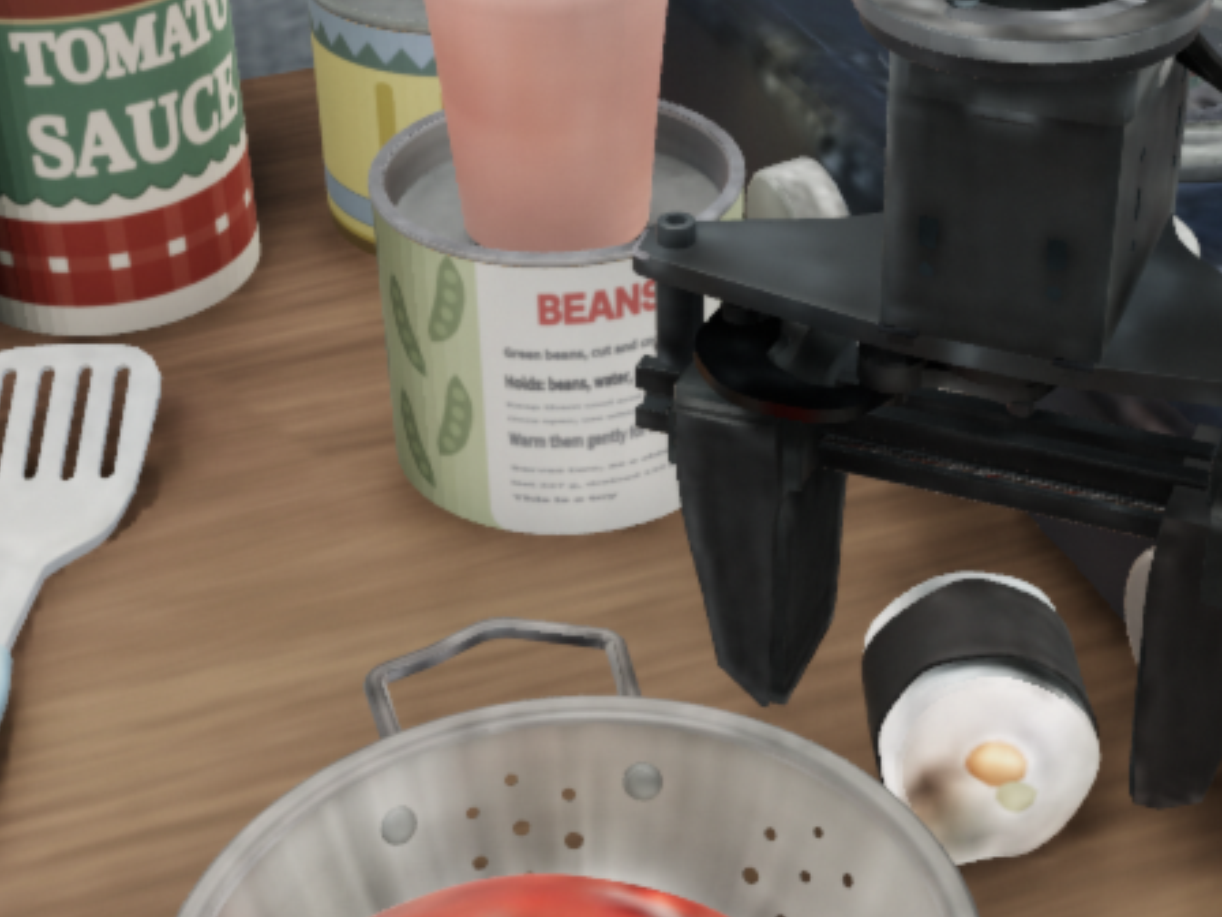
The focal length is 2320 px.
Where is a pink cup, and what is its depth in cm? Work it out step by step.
Location: (560, 47)
Opposite edges: (437, 72), (660, 72)
Size in pixels = 660 - 437 = 223 px
Physical size ≈ 3.7 cm
Distance = focal length * physical size / size in pixels = 2320 * 3.7 / 223 = 38.5 cm
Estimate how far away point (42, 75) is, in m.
0.431
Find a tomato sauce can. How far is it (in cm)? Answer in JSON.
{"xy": [75, 69], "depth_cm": 43.1}
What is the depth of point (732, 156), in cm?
40.4
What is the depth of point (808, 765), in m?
0.295
